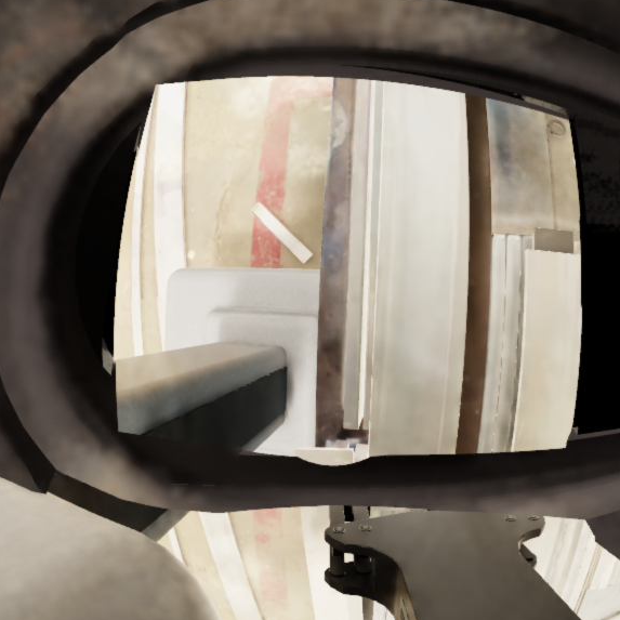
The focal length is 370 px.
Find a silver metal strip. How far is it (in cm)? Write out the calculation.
Location: (435, 277)
Edge pixels: (376, 269), (468, 273)
Size in pixels = sqrt((468 - 376)**2 + (273 - 269)**2) = 92 px
Physical size ~ 4.8 cm
Distance from the camera = focal length * physical size / size in pixels = 370 * 4.8 / 92 = 19.3 cm
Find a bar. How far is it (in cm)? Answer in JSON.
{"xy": [503, 410], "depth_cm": 23.2}
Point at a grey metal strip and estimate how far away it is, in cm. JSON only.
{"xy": [545, 237], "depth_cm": 21.2}
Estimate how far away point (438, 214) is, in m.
0.183
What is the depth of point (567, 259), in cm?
20.6
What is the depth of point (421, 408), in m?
0.190
